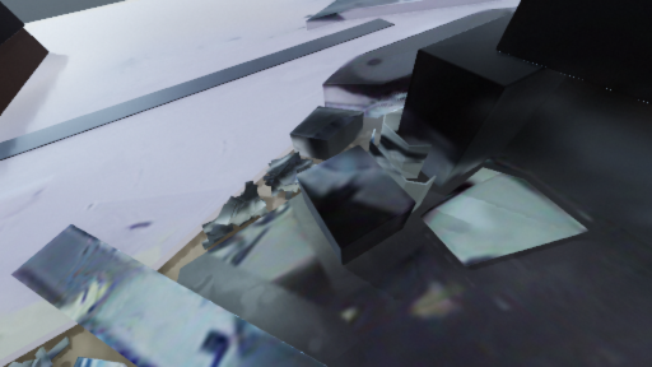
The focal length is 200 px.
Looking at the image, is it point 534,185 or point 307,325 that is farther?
point 534,185

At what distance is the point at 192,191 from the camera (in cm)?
12.1

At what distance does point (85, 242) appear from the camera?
0.10 metres

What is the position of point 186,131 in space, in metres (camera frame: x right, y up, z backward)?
(-0.107, 0.040, -0.156)

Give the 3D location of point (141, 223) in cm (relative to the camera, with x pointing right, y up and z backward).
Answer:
(-10.1, -2.2, -11.1)

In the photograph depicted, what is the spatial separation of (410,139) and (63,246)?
188 millimetres

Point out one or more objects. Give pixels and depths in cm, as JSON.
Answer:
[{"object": "pale flat scrap", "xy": [489, 230], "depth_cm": 8.7}, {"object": "flat grey strip", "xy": [243, 68], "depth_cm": 20.7}, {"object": "small dark grey block", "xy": [318, 139], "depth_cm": 11.7}]

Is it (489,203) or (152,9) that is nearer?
(489,203)

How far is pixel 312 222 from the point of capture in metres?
0.10

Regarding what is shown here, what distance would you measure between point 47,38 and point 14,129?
1.059 ft

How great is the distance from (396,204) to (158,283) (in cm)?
10.6

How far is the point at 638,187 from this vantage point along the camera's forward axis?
7.6 centimetres

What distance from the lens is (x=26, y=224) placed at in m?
0.12

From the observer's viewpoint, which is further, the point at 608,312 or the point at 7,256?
the point at 7,256

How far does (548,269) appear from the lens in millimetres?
79

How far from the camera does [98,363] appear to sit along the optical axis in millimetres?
77

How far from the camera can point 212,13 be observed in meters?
0.34

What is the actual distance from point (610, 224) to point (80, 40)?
2.019 ft
